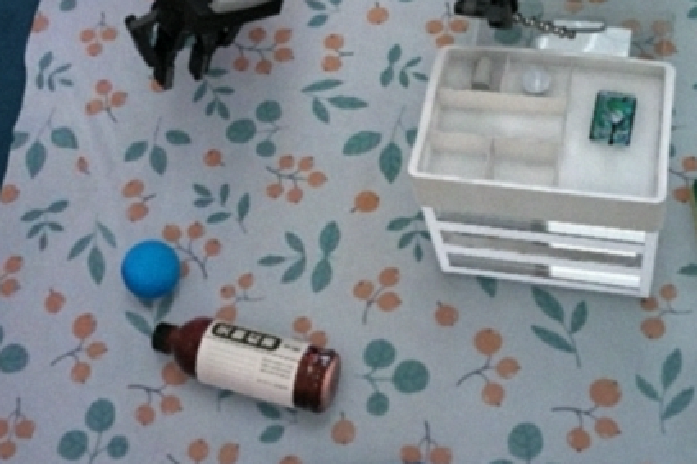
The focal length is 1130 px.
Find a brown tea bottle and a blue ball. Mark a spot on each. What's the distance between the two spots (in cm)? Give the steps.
Brown tea bottle: pixel (194, 356), depth ~ 112.9 cm
Blue ball: pixel (158, 279), depth ~ 118.8 cm
Gap across the image ~ 8.2 cm
Depth gap = 118.8 - 112.9 = 5.9 cm
Straight-line distance = sqrt(gap across the image**2 + depth gap**2) = sqrt(8.2**2 + 5.9**2) = 10.1 cm
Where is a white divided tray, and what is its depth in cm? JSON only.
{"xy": [446, 143], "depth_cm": 102.2}
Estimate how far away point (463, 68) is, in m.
1.07
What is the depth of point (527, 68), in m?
1.06
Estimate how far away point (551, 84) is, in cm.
104.8
